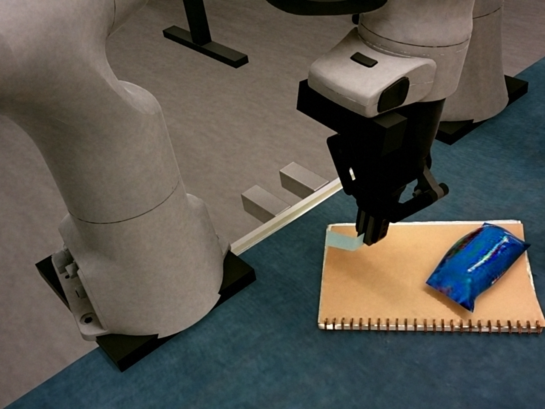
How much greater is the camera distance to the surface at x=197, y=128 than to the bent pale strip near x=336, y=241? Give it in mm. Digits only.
1822

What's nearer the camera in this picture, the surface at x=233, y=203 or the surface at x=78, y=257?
surface at x=78, y=257

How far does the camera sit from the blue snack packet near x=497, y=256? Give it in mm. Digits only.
635

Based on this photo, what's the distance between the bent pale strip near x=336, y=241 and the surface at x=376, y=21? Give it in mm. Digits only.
227

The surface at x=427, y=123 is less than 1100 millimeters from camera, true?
Yes

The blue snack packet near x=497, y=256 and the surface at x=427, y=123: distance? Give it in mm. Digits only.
184

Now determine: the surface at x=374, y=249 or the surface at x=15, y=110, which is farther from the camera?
surface at x=374, y=249

